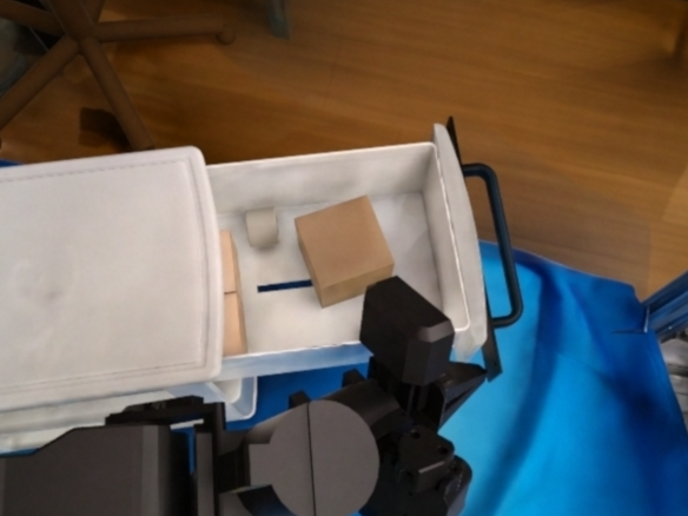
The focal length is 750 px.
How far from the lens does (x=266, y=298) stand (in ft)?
1.972

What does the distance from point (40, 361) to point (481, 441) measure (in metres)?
0.377

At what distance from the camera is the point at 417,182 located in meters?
0.613

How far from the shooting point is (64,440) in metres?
0.387

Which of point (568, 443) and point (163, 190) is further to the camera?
point (568, 443)

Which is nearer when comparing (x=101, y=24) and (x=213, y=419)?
(x=213, y=419)

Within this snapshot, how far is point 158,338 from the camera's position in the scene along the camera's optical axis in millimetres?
491

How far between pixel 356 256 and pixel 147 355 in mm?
164

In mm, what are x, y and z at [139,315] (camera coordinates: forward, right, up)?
(496, -134, -38)

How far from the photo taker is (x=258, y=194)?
600 mm

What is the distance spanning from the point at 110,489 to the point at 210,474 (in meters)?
0.050

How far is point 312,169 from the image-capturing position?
1.869 ft

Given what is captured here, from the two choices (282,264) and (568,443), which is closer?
(282,264)

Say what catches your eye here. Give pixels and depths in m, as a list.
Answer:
- brown cube (354,259): 0.553 m
- small cylinder (259,230): 0.592 m

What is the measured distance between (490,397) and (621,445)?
12.2 cm

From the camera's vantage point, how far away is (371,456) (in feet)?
1.197

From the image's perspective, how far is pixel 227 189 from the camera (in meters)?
0.584

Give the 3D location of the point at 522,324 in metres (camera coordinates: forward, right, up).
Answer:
(0.702, 0.168, -0.063)
